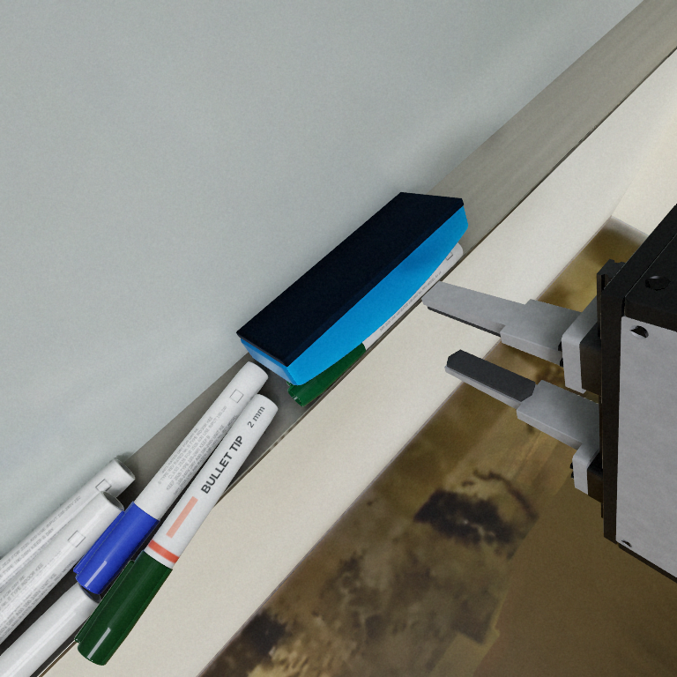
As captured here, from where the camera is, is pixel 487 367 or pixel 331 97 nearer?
pixel 331 97

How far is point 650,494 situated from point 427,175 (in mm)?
246

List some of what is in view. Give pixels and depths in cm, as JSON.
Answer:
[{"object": "marker", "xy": [232, 407], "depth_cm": 27.6}, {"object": "eraser", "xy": [278, 332], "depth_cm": 26.7}]

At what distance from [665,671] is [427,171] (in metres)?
1.026

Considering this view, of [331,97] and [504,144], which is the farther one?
[504,144]

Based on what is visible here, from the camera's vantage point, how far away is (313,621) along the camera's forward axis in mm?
947

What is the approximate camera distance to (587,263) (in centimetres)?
130.2

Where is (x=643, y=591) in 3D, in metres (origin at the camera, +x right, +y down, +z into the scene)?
(0.579, 0.480, 0.937)

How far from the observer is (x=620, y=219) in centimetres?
136.3

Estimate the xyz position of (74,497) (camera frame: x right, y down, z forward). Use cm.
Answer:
(-13.7, 8.3, 25.7)

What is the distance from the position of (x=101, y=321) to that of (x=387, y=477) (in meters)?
0.939

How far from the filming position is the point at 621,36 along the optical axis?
0.437 m

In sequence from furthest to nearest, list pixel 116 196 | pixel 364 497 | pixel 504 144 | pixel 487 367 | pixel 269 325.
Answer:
1. pixel 364 497
2. pixel 504 144
3. pixel 269 325
4. pixel 487 367
5. pixel 116 196

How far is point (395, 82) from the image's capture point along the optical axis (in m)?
0.254

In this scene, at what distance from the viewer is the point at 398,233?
0.963 ft

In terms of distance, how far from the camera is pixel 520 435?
3.589 ft

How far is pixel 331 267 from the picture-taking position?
11.63 inches

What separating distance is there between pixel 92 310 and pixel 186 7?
0.373 feet
